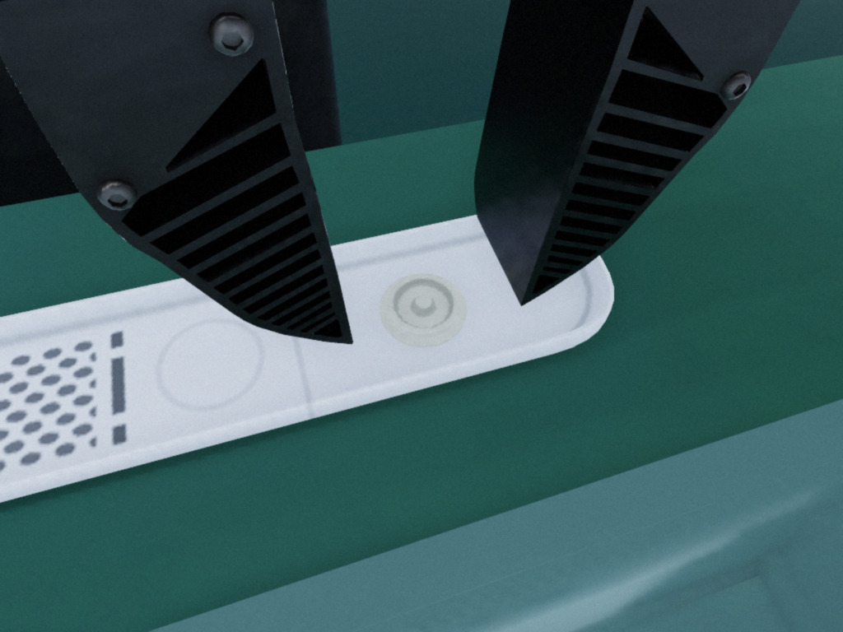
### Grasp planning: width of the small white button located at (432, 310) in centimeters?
1.8 cm

